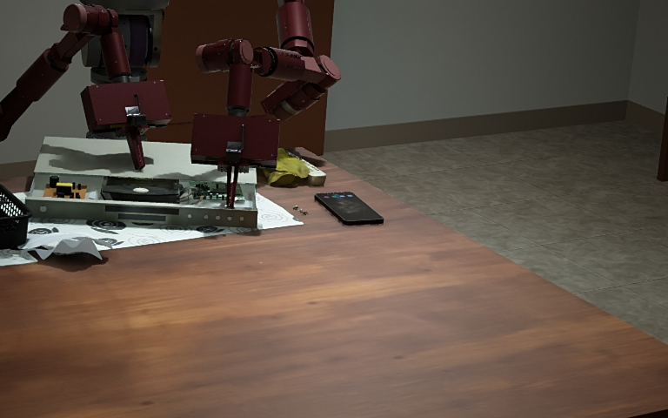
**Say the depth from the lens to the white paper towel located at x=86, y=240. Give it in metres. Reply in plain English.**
3.28m.

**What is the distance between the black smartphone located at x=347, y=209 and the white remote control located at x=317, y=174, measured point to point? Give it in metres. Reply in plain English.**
0.18m

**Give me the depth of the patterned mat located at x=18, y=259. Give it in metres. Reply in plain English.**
Looks like 3.29m.

